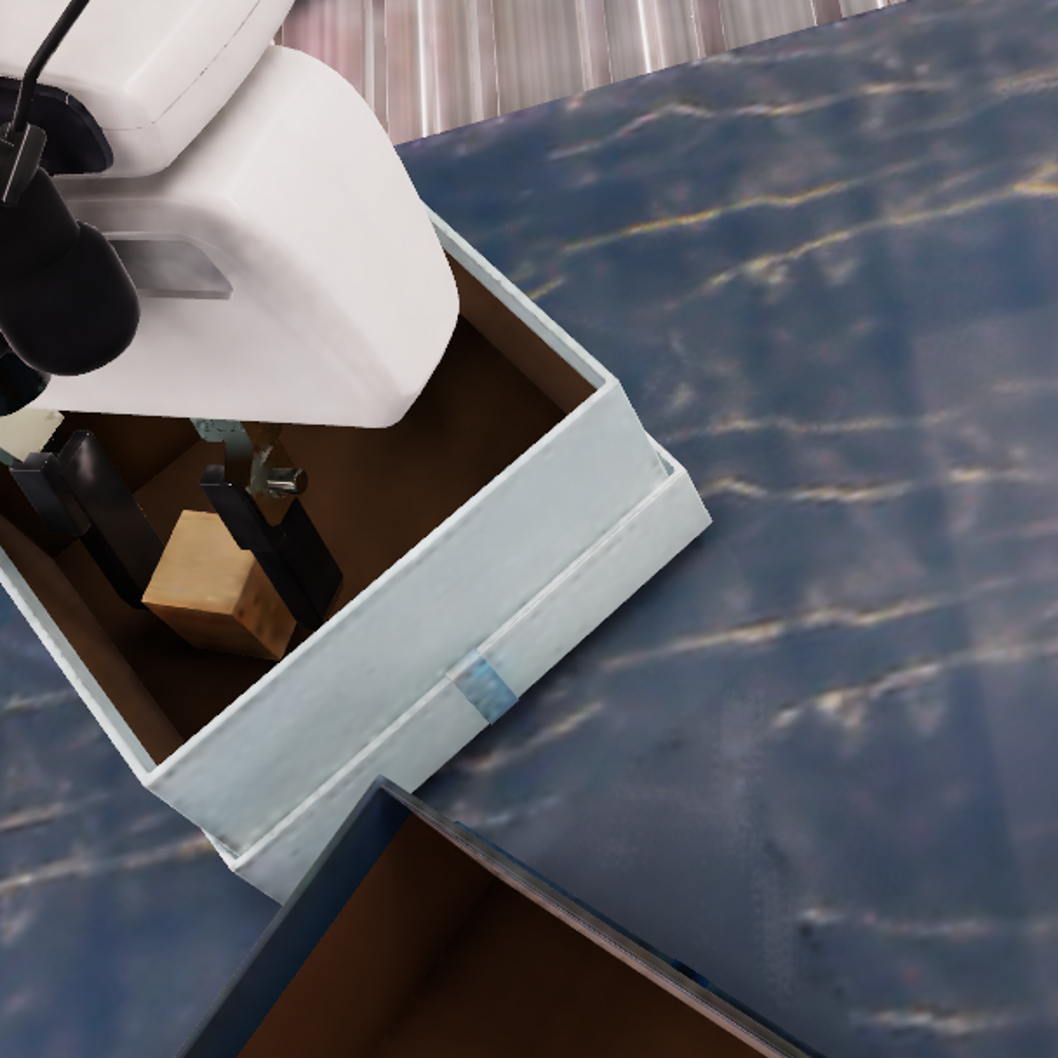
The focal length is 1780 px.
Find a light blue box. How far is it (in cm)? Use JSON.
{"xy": [665, 535], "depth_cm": 48.0}
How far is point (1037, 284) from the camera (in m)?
0.510
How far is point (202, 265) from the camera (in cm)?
37.1
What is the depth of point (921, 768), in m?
0.448
